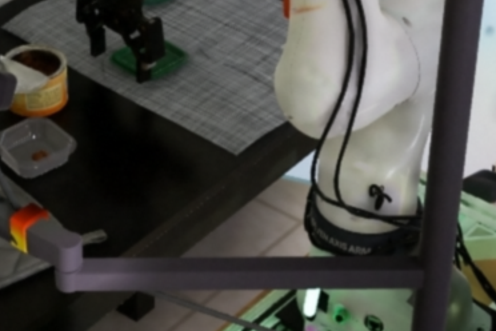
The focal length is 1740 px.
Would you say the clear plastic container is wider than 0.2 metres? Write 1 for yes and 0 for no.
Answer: 0
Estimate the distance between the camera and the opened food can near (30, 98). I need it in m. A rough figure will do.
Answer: Looks like 2.3 metres.
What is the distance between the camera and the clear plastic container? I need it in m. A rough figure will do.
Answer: Roughly 2.2 metres.
